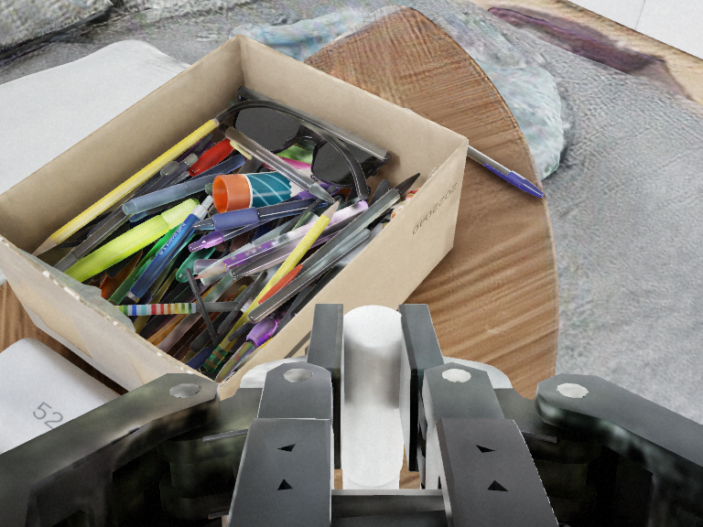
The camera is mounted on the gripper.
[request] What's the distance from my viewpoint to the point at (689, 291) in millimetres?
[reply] 1131 mm
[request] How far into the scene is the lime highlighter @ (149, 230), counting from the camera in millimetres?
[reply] 490 mm
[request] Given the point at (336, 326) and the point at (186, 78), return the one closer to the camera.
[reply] the point at (336, 326)
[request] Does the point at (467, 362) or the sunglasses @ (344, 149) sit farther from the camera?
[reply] the sunglasses @ (344, 149)
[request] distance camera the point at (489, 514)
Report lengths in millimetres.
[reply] 83 mm
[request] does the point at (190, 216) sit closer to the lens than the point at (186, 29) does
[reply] yep
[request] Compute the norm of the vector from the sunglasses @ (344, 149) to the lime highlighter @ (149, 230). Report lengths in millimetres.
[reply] 144 mm
